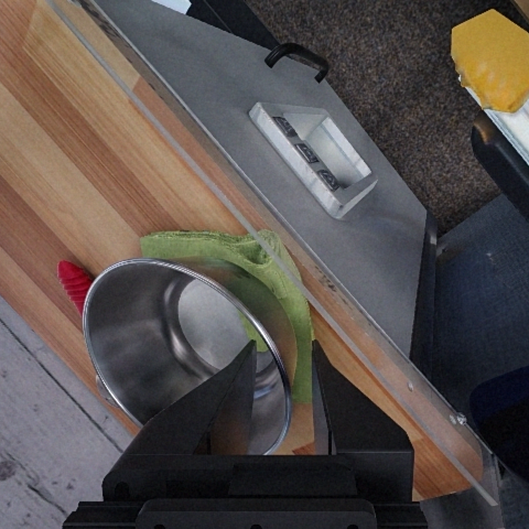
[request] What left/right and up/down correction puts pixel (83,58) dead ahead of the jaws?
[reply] left: 108 mm, up: 147 mm
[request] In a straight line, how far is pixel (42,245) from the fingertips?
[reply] 208 mm
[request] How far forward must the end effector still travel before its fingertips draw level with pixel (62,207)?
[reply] 77 mm
